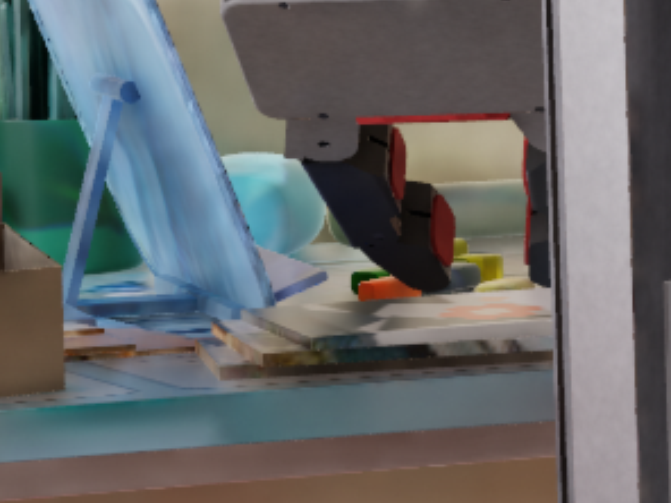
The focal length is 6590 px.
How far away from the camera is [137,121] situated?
346.7 cm

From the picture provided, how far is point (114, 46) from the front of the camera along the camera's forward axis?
3440 mm

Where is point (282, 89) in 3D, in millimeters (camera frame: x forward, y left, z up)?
(3273, 26, 80)

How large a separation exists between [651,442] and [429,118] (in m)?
0.90

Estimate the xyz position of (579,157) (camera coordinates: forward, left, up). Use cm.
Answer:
(240.0, -8.9, 3.4)

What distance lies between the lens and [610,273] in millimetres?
2394

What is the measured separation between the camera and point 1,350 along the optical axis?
310.4 cm

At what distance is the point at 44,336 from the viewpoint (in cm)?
312.1

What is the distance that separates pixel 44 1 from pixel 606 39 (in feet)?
4.00

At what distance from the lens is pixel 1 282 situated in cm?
310.1

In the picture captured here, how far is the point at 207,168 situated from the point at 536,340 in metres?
0.25

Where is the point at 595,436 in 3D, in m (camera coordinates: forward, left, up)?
(2.407, -0.095, -0.067)

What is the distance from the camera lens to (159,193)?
349.3 centimetres

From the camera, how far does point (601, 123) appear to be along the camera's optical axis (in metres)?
2.39

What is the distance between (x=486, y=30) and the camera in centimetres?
321.0

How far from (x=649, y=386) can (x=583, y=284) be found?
45 mm
